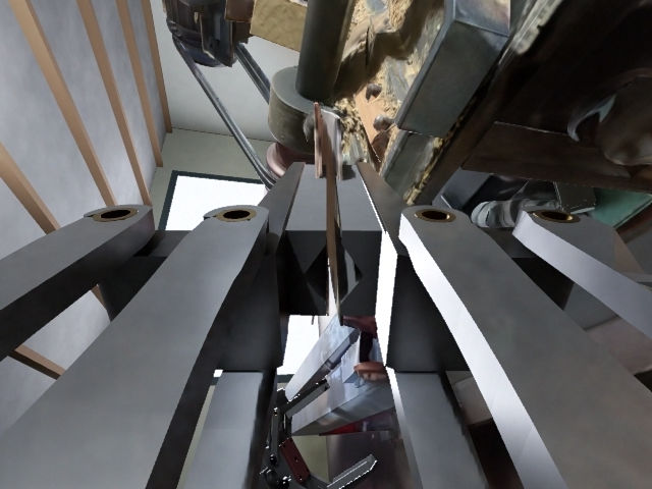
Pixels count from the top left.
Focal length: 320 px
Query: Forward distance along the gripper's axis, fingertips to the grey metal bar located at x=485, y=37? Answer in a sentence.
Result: The forward offset of the grey metal bar located at x=485, y=37 from the gripper's fingertips along the gripper's pointing direction is 102 mm.
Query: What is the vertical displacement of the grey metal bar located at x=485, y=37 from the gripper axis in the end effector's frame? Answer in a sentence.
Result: The gripper's vertical error to the grey metal bar located at x=485, y=37, expressed in its own frame, is 61 mm up.
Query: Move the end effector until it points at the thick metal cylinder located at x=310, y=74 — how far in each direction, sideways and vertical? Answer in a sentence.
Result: Relative to where the gripper currently aims, the thick metal cylinder located at x=310, y=74 lies 19 mm to the left and 51 mm up.
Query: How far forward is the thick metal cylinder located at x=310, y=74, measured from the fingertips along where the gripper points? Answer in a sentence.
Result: In the gripper's forward direction, the gap from the tips to the thick metal cylinder located at x=310, y=74 measures 277 mm.
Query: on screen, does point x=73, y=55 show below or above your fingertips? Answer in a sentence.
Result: Point x=73, y=55 appears above the fingertips in the picture.
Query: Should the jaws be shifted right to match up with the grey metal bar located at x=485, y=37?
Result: yes
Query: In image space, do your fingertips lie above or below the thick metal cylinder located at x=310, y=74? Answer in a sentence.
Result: The fingertips appear below the thick metal cylinder located at x=310, y=74 in the shot.
